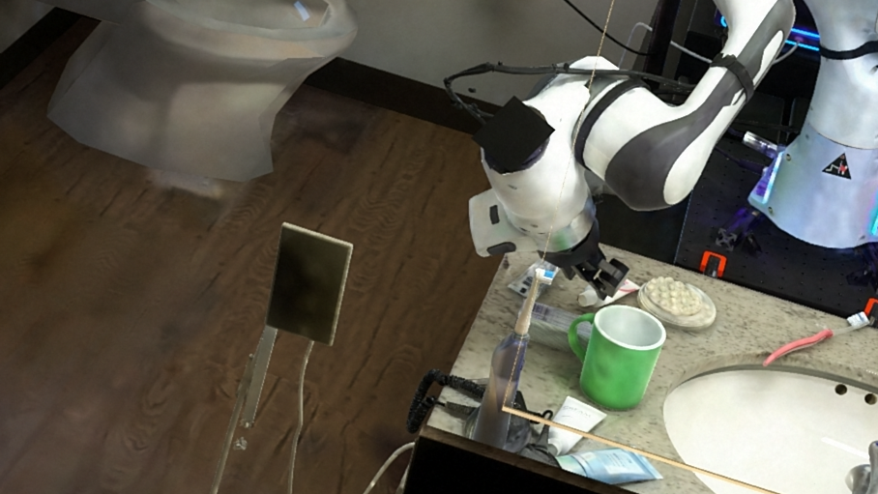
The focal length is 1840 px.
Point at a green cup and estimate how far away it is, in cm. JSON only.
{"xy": [622, 372], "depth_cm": 190.9}
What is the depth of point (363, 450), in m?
3.14
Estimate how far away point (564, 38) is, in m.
4.00
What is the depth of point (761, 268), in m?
2.37
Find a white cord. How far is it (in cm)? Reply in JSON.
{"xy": [388, 463], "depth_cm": 182.6}
